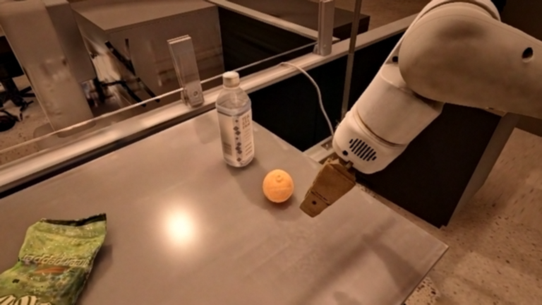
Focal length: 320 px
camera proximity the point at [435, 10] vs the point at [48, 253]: The point at [435, 10].
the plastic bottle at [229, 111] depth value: 60 centimeters.
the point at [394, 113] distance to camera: 34 centimeters.
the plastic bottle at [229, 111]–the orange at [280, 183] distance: 16 centimeters.
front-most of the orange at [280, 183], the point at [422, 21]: The point at [422, 21].
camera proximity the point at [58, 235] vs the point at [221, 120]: The point at [58, 235].
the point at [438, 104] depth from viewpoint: 34 centimeters.
